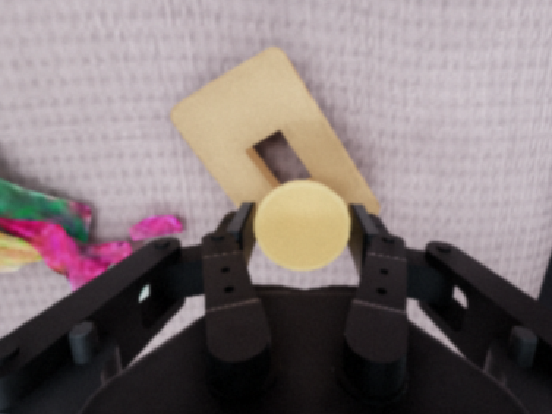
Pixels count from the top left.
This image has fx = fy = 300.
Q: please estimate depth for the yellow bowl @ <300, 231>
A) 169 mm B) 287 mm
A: A) 169 mm
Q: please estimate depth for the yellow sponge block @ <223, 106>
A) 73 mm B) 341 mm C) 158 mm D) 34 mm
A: C) 158 mm
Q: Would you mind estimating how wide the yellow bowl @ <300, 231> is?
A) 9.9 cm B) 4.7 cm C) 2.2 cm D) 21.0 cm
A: B) 4.7 cm
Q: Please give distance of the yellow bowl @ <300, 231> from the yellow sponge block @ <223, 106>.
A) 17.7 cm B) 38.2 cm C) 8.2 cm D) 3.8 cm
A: C) 8.2 cm
